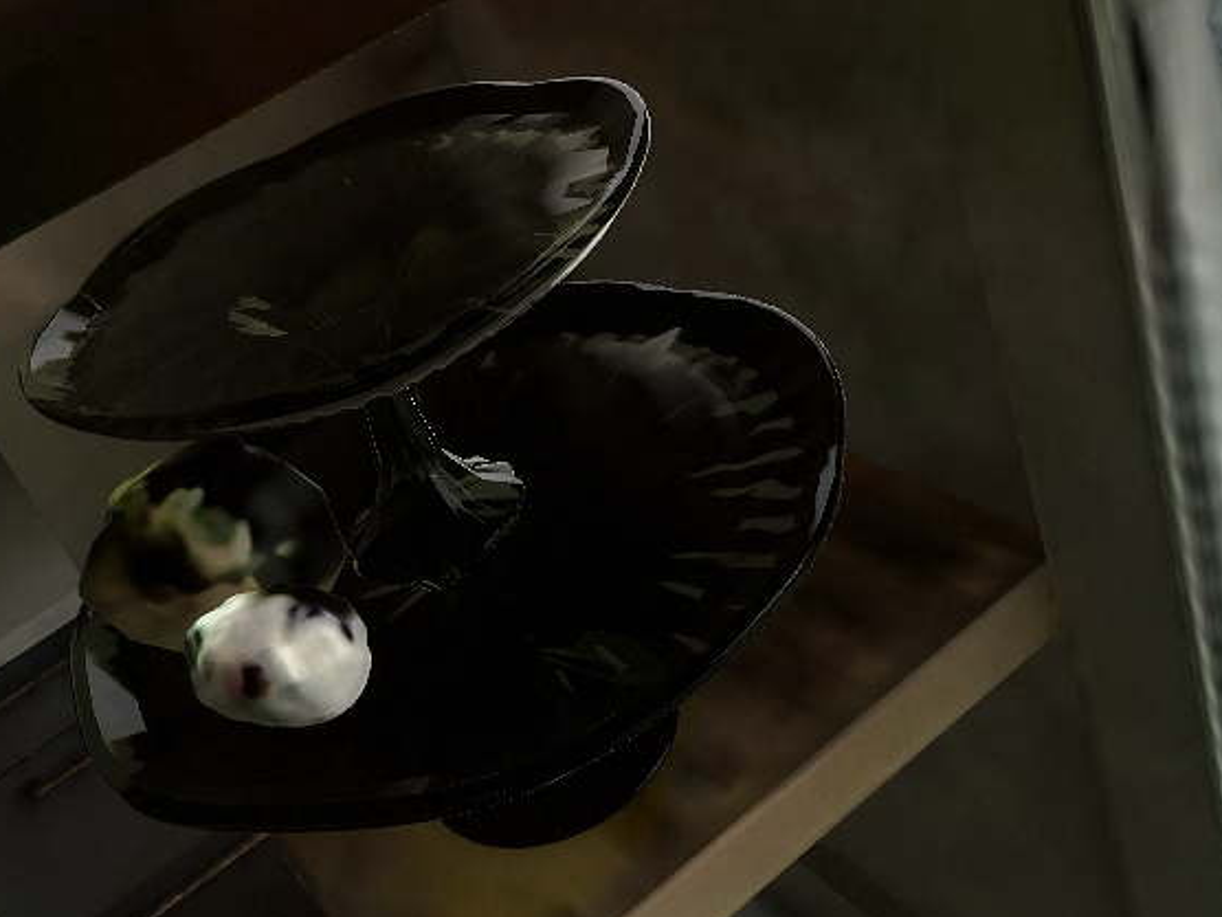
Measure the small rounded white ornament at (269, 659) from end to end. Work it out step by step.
Physical size ≈ 5.7 cm
Edge pixels: (191, 677), (366, 638)
Size in the image = sqrt((366 - 191)^2 + (677 - 638)^2) = 179 px
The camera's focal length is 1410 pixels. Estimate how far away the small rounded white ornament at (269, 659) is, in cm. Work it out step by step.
Depth = focal length * physical size / size in the image = 1410 * 5.7 / 179 = 44.9 cm
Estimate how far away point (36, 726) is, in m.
2.024
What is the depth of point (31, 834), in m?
2.064
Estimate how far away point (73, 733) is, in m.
2.056
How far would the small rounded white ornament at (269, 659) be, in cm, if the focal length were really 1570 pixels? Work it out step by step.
Depth = focal length * physical size / size in the image = 1570 * 5.7 / 179 = 50.0 cm
